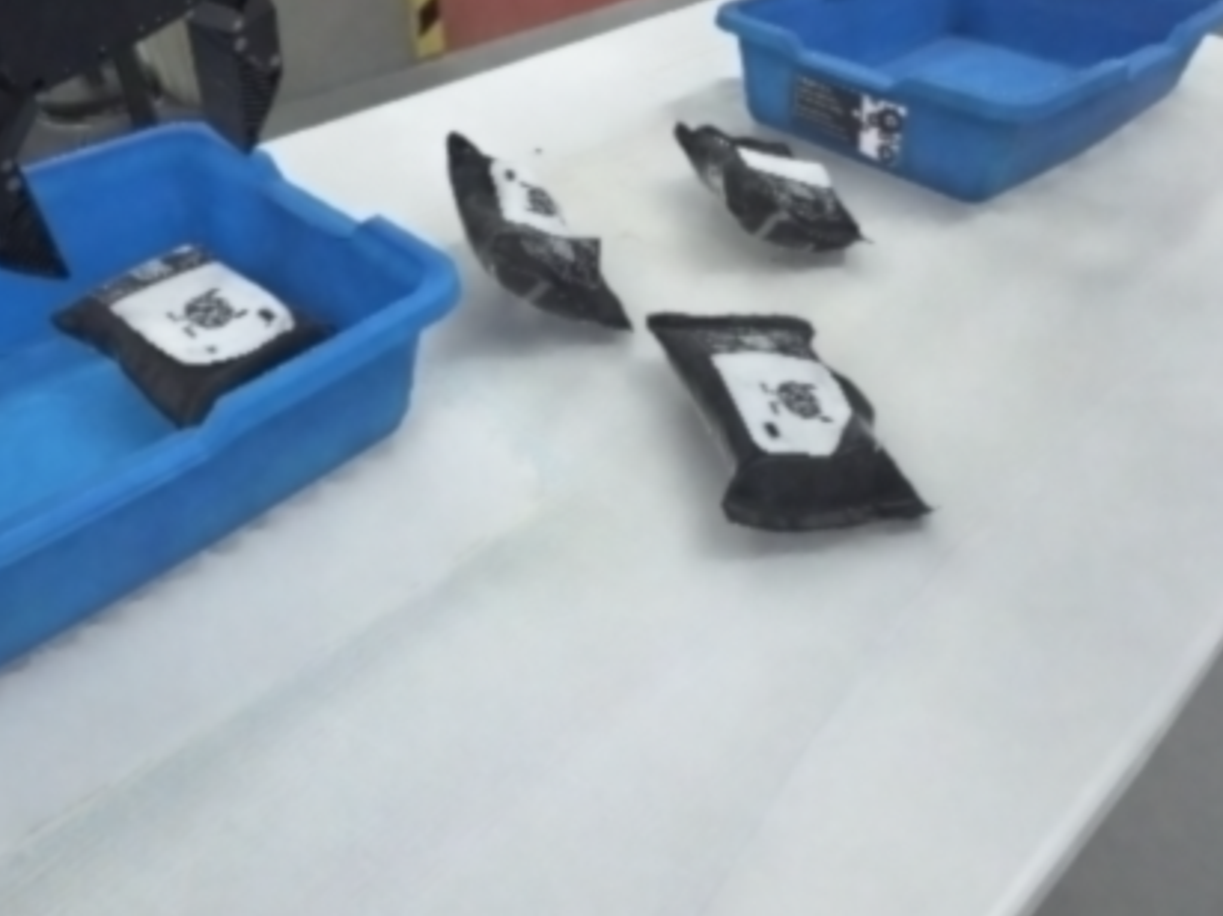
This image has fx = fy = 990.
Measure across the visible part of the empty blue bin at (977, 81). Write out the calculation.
Real size ≈ 30.9 cm
Opposite edges: (715, 14), (1154, 105)
Size in pixels = √((1154 − 715)² + (105 − 14)²) = 448 px
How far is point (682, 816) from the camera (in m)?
0.299
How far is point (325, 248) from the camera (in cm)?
45.9
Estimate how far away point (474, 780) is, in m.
0.309
